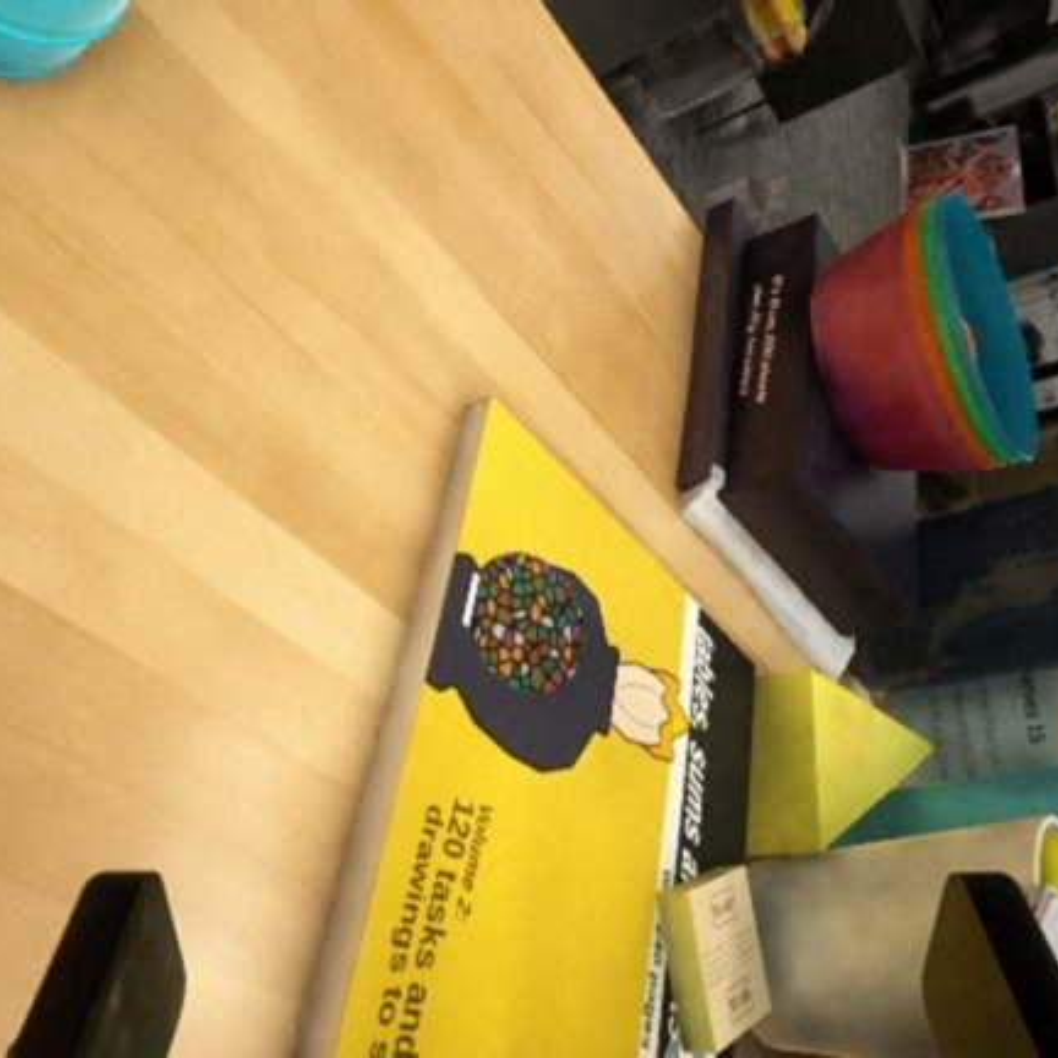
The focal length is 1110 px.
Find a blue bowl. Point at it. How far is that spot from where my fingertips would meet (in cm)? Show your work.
Where the fingertips would meet: pixel (549, 838), depth ≈ 13.6 cm
Blue bowl: pixel (985, 292), depth ≈ 54.3 cm
Ahead = object depth - fingertip depth = 54.3 - 13.6 = 40.7 cm
Right of the fingertips ≈ 21.8 cm
Down from the fingertips ≈ -15.4 cm
Total distance = √(ahead² + right² + down²) = √(40.7² + 21.8² + (-15.4)²) = 48.7 cm
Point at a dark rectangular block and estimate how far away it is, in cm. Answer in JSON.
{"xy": [811, 481], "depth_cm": 45.5}
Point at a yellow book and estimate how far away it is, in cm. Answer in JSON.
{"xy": [530, 855], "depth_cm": 32.4}
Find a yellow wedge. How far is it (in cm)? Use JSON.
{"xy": [799, 733], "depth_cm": 45.6}
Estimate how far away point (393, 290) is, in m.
0.352
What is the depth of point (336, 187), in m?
0.341
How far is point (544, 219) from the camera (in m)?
0.441
